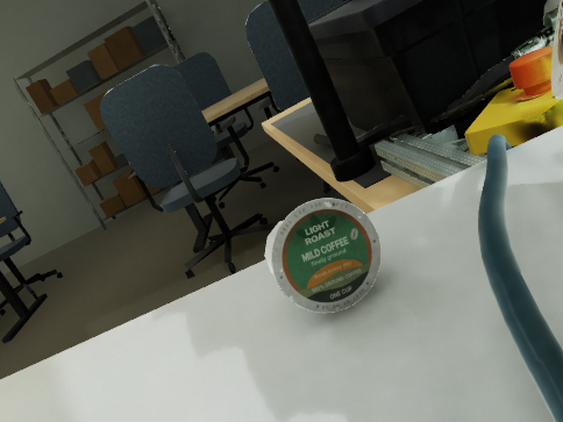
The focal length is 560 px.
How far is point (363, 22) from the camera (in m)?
0.60
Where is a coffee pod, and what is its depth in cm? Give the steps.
Location: (314, 251)
Endpoints: (299, 205), (352, 304)
Span in the image = √((352 − 299)² + (304 − 205)²) = 112 px
Physical span ≈ 5.0 cm
Distance = focal length × physical span ÷ span in the image = 560 × 5.0 ÷ 112 = 25.0 cm
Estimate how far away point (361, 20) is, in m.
0.61
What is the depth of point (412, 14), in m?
0.60
